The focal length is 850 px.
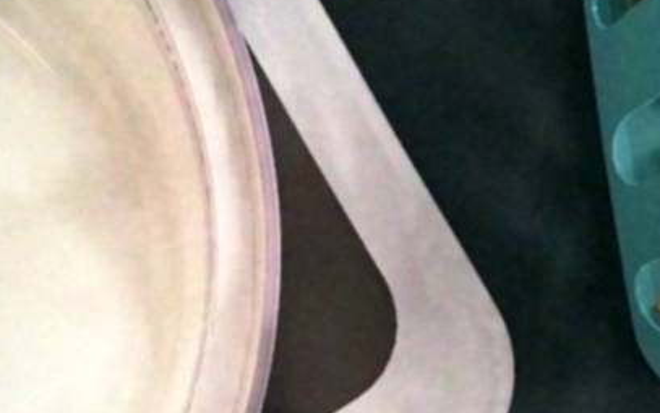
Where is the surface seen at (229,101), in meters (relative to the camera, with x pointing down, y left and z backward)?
(-0.010, 0.010, -0.085)

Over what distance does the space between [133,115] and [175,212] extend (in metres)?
0.016

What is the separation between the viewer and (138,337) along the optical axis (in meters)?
0.124

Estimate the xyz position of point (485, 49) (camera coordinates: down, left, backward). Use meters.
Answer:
(-0.034, -0.034, -0.188)

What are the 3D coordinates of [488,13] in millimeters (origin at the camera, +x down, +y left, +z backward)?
(-42, -35, -190)

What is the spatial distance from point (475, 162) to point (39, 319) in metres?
0.098

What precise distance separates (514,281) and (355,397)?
0.060 metres

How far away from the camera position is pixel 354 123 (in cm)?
14.3

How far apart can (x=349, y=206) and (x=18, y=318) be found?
0.053 m

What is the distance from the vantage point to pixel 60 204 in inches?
4.96

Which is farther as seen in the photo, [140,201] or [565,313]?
[565,313]

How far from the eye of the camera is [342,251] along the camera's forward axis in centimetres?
13.9

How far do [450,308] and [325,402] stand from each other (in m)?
0.026

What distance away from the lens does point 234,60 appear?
0.260 feet

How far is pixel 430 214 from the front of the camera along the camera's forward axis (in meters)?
0.144

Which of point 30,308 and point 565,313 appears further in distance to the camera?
point 565,313

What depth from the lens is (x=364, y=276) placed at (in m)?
0.139

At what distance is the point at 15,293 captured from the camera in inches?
4.83

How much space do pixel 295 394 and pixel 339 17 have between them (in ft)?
0.278

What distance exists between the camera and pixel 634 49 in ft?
0.533
